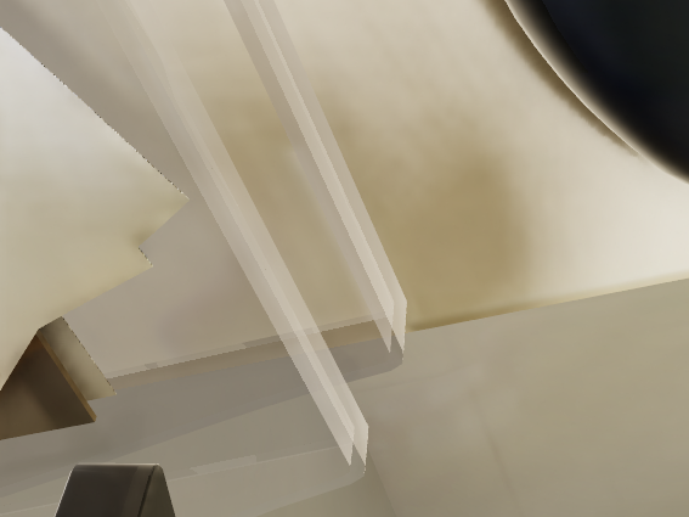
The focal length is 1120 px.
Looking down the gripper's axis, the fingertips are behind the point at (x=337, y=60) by 11.0 cm.
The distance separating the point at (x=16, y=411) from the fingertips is 13.2 cm.
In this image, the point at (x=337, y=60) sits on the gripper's left.
